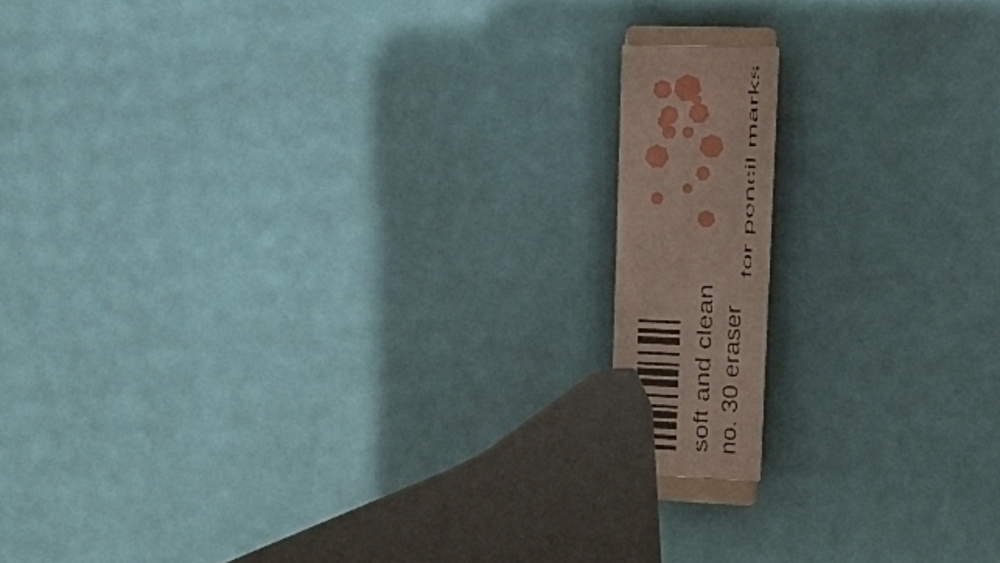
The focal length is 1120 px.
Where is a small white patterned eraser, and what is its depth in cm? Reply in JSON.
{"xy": [683, 118], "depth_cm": 11.7}
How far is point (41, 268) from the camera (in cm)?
13.8
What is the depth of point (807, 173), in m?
0.126
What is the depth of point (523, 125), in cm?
12.9
